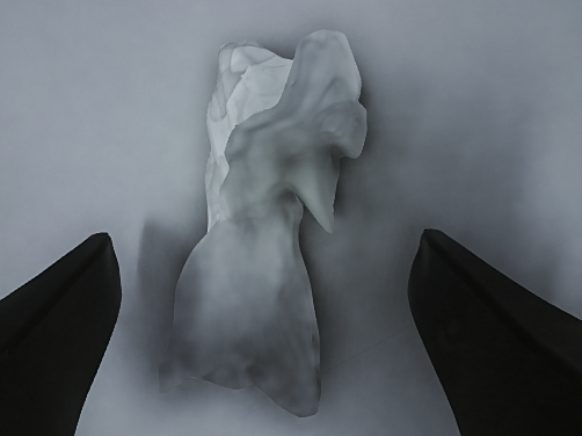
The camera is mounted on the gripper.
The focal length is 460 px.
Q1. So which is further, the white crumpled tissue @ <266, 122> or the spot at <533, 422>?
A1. The white crumpled tissue @ <266, 122>.

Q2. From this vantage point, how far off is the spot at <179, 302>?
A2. About 0.124 metres.

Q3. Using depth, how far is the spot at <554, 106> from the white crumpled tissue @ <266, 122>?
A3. About 0.095 metres.

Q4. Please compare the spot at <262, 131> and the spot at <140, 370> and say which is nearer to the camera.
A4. The spot at <262, 131>.

